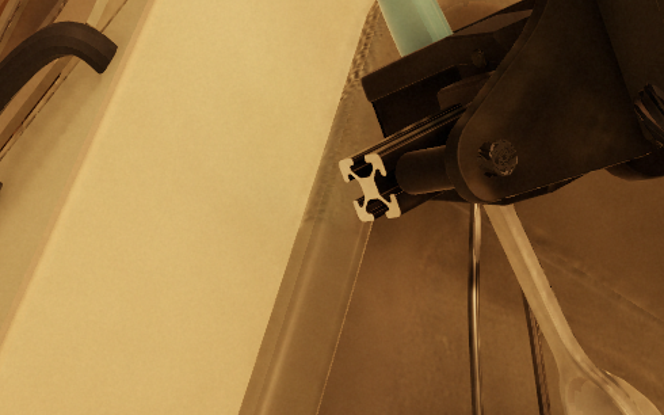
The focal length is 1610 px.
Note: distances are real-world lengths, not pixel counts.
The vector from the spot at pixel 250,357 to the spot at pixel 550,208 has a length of 156 mm.
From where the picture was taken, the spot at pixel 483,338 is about 432 mm away.
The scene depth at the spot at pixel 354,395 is 400 mm.
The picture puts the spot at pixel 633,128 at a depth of 247 mm.
